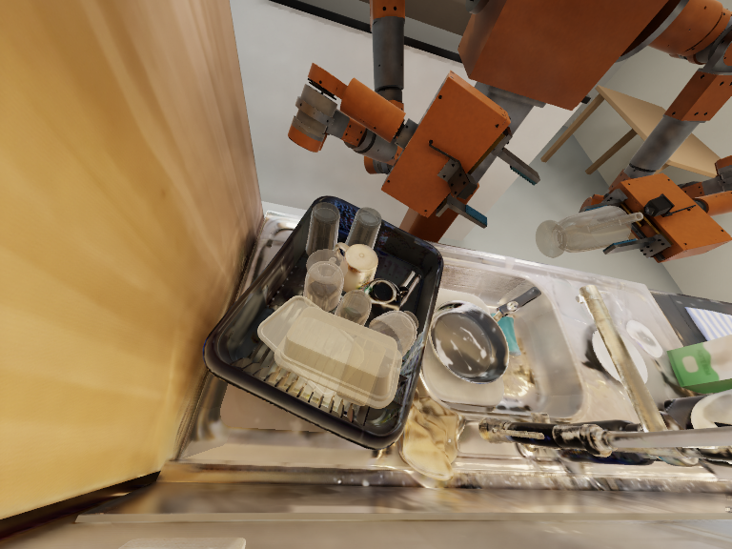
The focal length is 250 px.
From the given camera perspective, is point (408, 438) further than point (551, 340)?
No

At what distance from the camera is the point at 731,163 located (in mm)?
464

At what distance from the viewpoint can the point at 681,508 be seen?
1.149 feet

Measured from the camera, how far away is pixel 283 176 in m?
1.565

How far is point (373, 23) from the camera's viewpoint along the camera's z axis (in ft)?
1.664

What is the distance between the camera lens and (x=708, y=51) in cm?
52.4

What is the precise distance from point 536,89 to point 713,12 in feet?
1.029

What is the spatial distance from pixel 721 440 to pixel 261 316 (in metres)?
0.521

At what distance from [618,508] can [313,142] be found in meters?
0.633

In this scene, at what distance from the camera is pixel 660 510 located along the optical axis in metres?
0.334

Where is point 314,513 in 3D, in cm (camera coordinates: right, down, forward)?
(-5.1, 23.4, 24.7)

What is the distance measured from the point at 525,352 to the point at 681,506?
393 millimetres

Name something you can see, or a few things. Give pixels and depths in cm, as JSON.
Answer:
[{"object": "clear cup", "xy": [330, 278], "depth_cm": 40.9}, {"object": "tap", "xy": [656, 433], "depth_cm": 19.7}, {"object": "frying pan", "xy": [456, 327], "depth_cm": 65.6}, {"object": "translucent plastic container", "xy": [352, 360], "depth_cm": 35.0}]

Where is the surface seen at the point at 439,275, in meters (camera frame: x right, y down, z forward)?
(0.149, 0.003, 0.510)

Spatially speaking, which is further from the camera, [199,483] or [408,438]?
[408,438]

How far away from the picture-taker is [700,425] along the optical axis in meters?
0.535

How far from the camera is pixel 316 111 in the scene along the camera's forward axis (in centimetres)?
32.0
